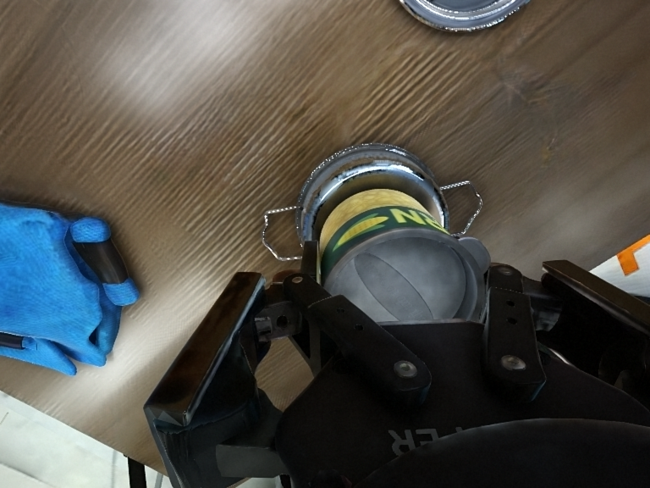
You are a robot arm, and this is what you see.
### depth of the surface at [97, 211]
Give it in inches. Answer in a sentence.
The surface at [97, 211] sits 8.0 in from the camera.

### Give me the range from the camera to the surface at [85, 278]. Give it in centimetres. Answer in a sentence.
The surface at [85, 278] is at a depth of 19.9 cm.

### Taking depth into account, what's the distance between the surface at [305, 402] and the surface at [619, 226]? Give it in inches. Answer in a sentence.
Taking depth into account, the surface at [305, 402] and the surface at [619, 226] are 10.3 in apart.

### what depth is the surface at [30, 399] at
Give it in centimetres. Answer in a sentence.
Measured from the camera, the surface at [30, 399] is 27.0 cm away.

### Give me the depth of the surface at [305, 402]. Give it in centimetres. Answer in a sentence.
In camera coordinates, the surface at [305, 402] has a depth of 7.3 cm.

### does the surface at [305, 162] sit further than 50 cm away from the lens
no

